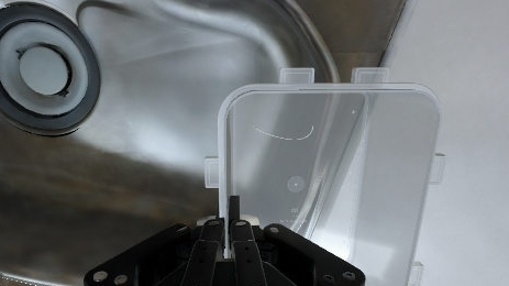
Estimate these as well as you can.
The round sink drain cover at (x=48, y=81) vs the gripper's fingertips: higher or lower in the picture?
Higher
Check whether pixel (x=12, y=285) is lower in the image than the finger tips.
Yes
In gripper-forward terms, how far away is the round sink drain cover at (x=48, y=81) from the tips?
11.8 in
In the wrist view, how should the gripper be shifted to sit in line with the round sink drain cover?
Left 11.6 in and up 2.5 in
